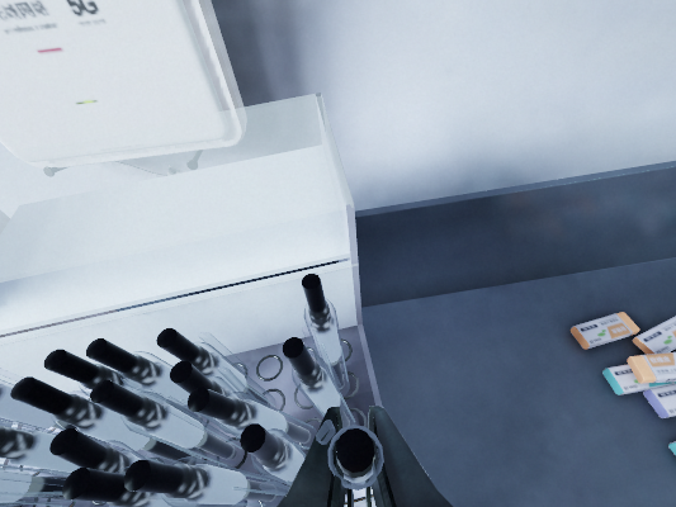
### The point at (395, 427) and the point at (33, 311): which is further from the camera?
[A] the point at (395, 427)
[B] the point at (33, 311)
[B] the point at (33, 311)

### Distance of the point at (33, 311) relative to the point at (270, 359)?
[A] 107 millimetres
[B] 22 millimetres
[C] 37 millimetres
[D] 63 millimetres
[A] 107 millimetres

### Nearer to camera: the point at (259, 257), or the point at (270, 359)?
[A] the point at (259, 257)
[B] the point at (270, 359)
[A] the point at (259, 257)

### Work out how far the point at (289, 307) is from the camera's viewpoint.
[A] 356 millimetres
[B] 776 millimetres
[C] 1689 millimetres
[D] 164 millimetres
[D] 164 millimetres

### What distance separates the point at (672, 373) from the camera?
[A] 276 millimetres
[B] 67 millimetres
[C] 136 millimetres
[A] 276 millimetres

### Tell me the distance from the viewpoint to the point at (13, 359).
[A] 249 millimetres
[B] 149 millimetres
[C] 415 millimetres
[B] 149 millimetres

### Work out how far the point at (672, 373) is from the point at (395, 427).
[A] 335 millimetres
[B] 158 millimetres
[A] 335 millimetres

